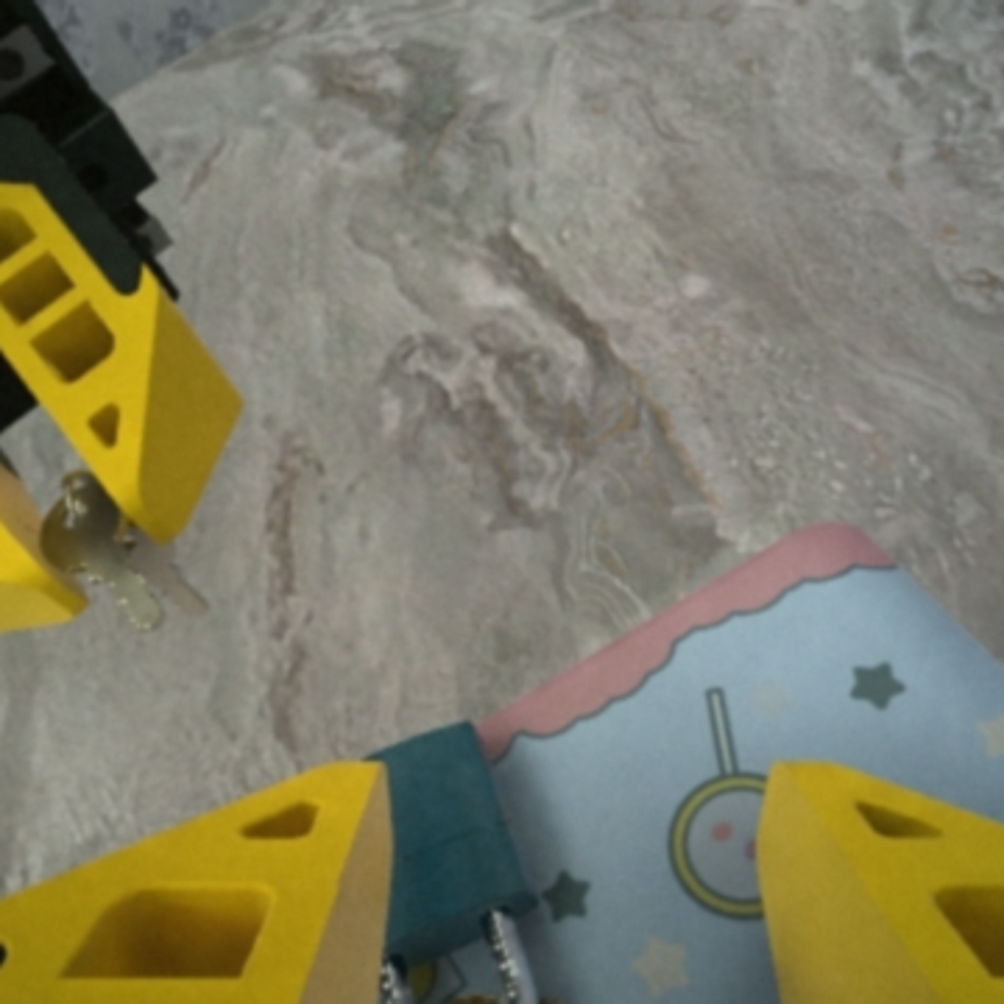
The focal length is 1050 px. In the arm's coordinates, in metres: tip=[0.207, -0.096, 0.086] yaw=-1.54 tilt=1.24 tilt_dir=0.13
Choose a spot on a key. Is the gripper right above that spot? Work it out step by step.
Key: pixel (85, 550)
Where the gripper would land: (644, 912)
Gap right in the picture ~ -0.078 m
Gap up in the picture ~ 0.054 m
Picture right, in the arm's axes = (cos(yaw), sin(yaw)) = (cos(-1.54), sin(-1.54)) = (0.031, -1.000)
Picture up, in the arm's axes = (-sin(yaw), cos(yaw)) = (1.000, 0.031)
Move = gap right * picture right + gap up * picture up = -0.078 * (0.031, -1.000) + 0.054 * (1.000, 0.031) = (0.052, 0.080) m
Goal = tip + move = (0.207, -0.096) + (0.052, 0.080) = (0.259, -0.016) m
Length of the move = sqrt(0.052**2 + 0.080**2) = 0.095 m
Lined up (within 0.02 m)? 0.095 >= 0.02, so no
